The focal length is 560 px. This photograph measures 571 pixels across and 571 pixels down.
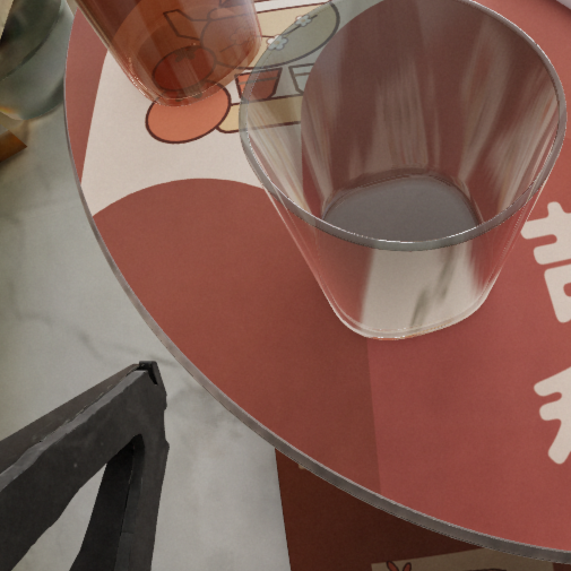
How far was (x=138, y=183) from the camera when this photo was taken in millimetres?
224

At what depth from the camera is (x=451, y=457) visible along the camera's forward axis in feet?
0.552

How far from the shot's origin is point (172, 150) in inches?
8.89

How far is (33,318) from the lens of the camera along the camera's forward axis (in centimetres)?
73.9

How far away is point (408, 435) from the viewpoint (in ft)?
0.568

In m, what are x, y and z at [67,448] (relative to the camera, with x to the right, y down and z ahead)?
(-0.031, 0.023, 0.074)

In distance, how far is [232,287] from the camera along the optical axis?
201 mm

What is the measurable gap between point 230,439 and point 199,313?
0.461m

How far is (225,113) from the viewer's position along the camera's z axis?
227mm

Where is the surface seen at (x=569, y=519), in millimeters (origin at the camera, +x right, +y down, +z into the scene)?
(89, 77, 153)

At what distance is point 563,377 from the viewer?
0.551ft

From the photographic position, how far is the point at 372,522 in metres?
0.562

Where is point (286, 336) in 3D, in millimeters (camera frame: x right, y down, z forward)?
(0, 17, 192)

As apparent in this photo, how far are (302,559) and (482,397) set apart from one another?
0.478 metres
